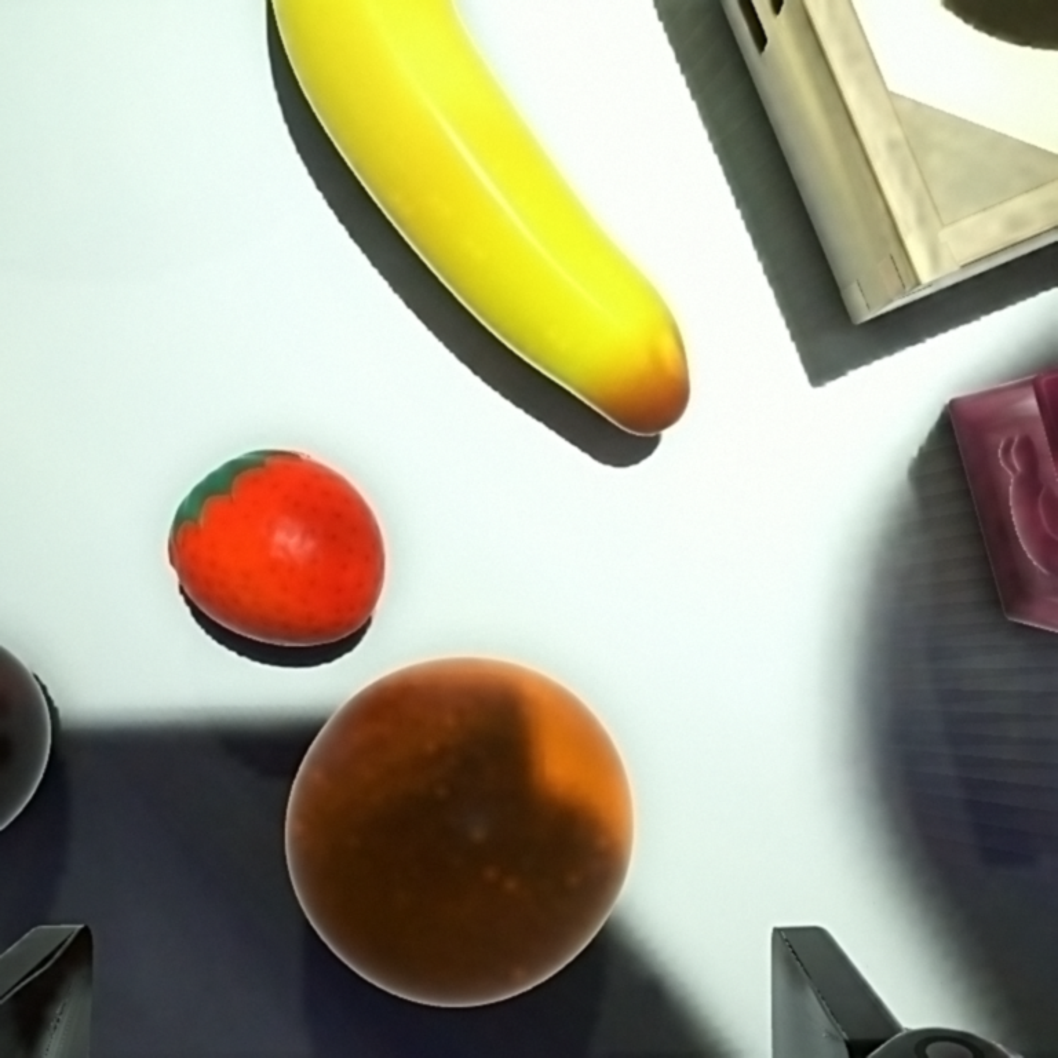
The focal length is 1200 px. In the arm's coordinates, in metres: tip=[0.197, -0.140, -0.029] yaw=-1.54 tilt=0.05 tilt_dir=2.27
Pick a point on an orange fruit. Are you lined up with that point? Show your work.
Orange fruit: at (445, 842)
Going straight down, the gripper lands at: (469, 852)
Error right in the image ≈ -0.004 m
Error up in the image ≈ 0.002 m
Image right, in the arm's axes = (cos(yaw), sin(yaw)) = (cos(-1.54), sin(-1.54)) = (0.031, -1.000)
Image up, in the arm's axes = (-sin(yaw), cos(yaw)) = (1.000, 0.031)
Move = error right · image right + error up · image up = -0.004 · (0.031, -1.000) + 0.002 · (1.000, 0.031) = (0.002, 0.004) m
Target = tip + move = (0.197, -0.140) + (0.002, 0.004) = (0.199, -0.136) m
Distance to move = √(0.002² + 0.004²) = 0.004 m
Lined up (within 0.02 m)? 0.004 < 0.02, so yes
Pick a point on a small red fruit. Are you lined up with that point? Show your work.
Small red fruit: at (250, 540)
Going straight down, the gripper lands at: (469, 852)
Error right in the image ≈ -0.046 m
Error up in the image ≈ 0.054 m
Image right, in the arm's axes = (cos(yaw), sin(yaw)) = (cos(-1.54), sin(-1.54)) = (0.031, -1.000)
Image up, in the arm's axes = (-sin(yaw), cos(yaw)) = (1.000, 0.031)
Move = error right · image right + error up · image up = -0.046 · (0.031, -1.000) + 0.054 · (1.000, 0.031) = (0.053, 0.048) m
Target = tip + move = (0.197, -0.140) + (0.053, 0.048) = (0.250, -0.092) m
Distance to move = √(0.053² + 0.048²) = 0.072 m
Lined up (within 0.02 m)? 0.072 ≥ 0.02, so no
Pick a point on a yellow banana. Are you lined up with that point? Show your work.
Yellow banana: at (489, 210)
Going straight down, the gripper lands at: (469, 852)
Error right in the image ≈ 0.003 m
Error up in the image ≈ 0.121 m
Image right, in the arm's axes = (cos(yaw), sin(yaw)) = (cos(-1.54), sin(-1.54)) = (0.031, -1.000)
Image up, in the arm's axes = (-sin(yaw), cos(yaw)) = (1.000, 0.031)
Move = error right · image right + error up · image up = 0.003 · (0.031, -1.000) + 0.121 · (1.000, 0.031) = (0.121, 0.001) m
Target = tip + move = (0.197, -0.140) + (0.121, 0.001) = (0.318, -0.139) m
Distance to move = √(0.121² + 0.001²) = 0.121 m
Lined up (within 0.02 m)? 0.121 ≥ 0.02, so no
